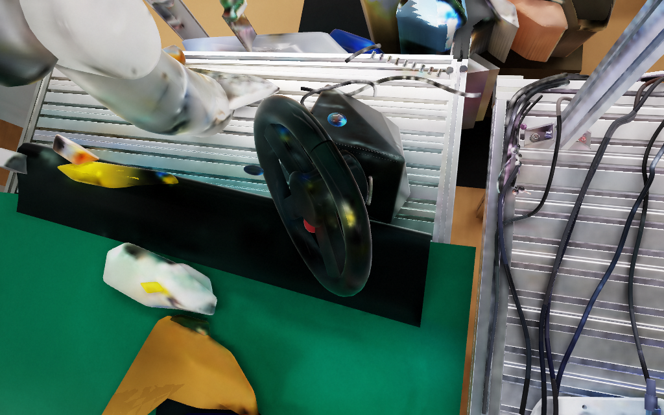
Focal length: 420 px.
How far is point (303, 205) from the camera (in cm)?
58.8
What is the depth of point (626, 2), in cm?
139.2
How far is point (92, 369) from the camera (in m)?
0.763
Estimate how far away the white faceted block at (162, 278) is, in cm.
73.1
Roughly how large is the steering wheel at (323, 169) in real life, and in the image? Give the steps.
Physical size ≈ 25.7 cm
Edge pixels: (290, 237), (358, 100)
Apparent size = √((358 - 290)² + (237 - 100)²) = 153 px
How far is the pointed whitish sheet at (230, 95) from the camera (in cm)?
78.2
